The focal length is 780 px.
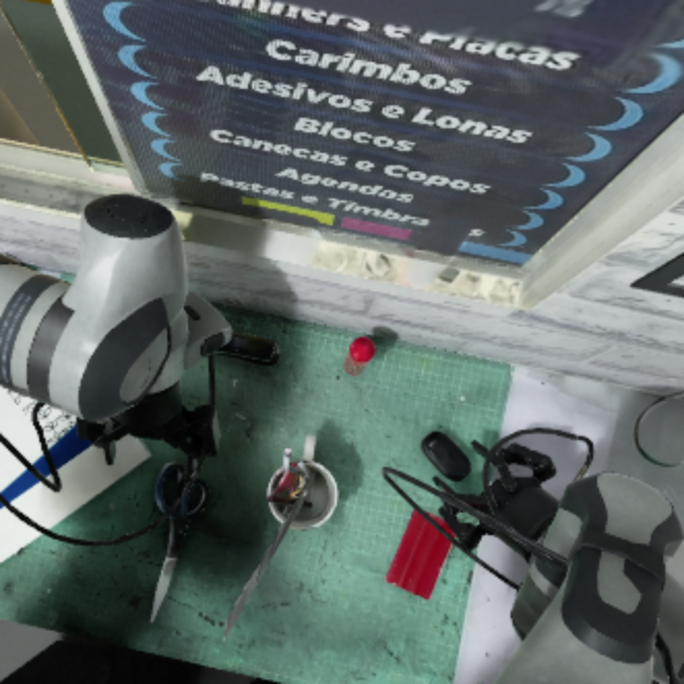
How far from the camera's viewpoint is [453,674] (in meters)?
0.985

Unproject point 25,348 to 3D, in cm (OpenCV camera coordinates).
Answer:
(-23.4, 0.5, 55.9)

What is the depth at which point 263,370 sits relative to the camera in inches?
40.67

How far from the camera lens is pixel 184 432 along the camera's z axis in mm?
814

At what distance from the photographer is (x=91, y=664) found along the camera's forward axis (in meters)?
1.499

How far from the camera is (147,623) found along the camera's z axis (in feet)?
3.162

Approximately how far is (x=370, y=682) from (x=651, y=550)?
497mm

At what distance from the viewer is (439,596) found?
3.282 ft

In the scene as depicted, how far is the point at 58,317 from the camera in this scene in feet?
1.849

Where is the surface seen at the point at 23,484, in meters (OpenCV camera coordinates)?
(-0.411, 0.184, 0.961)

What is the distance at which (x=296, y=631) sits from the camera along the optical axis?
978 millimetres

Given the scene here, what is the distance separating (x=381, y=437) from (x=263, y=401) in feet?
0.529

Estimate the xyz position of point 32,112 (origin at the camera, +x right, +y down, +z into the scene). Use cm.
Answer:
(-73.3, -53.5, 184.0)

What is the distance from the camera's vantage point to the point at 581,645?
20.02 inches
